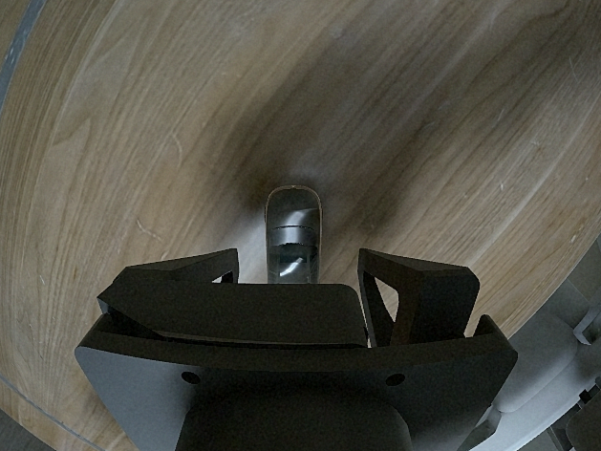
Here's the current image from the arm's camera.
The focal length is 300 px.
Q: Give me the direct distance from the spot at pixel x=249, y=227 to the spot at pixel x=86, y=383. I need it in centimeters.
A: 27.5
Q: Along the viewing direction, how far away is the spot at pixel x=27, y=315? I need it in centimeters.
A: 20.8
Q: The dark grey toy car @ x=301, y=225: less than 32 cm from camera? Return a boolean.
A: True
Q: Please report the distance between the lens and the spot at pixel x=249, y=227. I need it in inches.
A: 6.9
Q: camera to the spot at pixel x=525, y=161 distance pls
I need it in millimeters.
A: 159
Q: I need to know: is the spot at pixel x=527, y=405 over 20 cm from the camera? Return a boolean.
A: True
